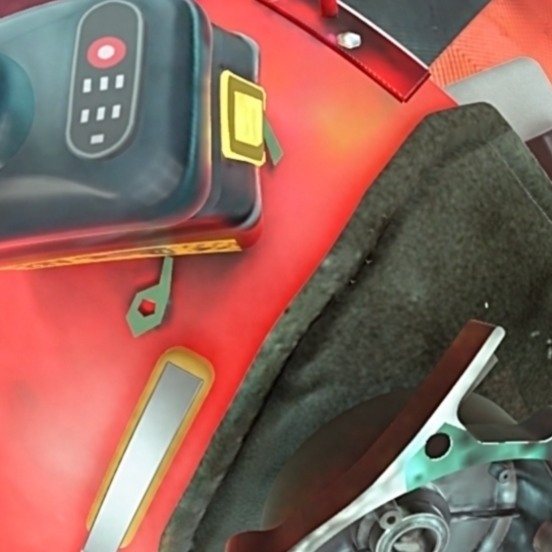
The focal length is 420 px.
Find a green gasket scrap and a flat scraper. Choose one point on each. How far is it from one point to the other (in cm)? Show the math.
Green gasket scrap: at (141, 327), depth ~ 17.0 cm
Flat scraper: at (160, 427), depth ~ 16.3 cm
Difference in the image plane ~ 4.2 cm
Depth difference = 17.0 - 16.3 = 0.7 cm
Distance = sqrt(difference in the image plane**2 + depth difference**2) = sqrt(4.2**2 + 0.7**2) = 4.3 cm
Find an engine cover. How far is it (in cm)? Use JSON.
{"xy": [415, 505], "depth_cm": 16.9}
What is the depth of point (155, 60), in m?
0.081
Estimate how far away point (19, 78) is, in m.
0.073
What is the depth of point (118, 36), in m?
0.074
